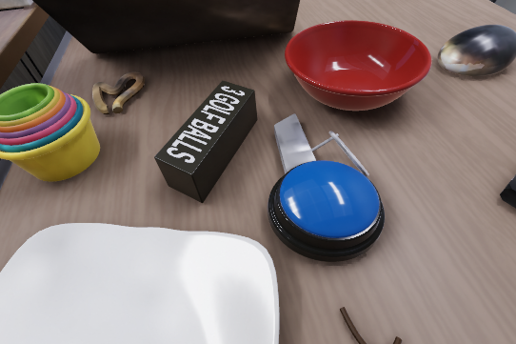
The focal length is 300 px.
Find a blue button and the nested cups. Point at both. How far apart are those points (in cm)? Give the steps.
Blue button: at (306, 210), depth ≈ 21.6 cm
Nested cups: at (49, 130), depth ≈ 25.4 cm
Difference across the image ≈ 22.4 cm
Depth difference = 25.4 − 21.6 = 3.8 cm
Distance = √(difference across the image² + depth difference²) = √(22.4² + 3.8²) = 22.7 cm
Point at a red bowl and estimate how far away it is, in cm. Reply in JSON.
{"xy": [343, 80], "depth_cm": 38.1}
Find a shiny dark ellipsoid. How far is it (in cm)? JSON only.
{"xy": [496, 50], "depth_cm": 36.2}
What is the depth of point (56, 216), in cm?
26.4
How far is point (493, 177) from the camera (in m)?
0.272
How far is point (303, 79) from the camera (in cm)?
30.7
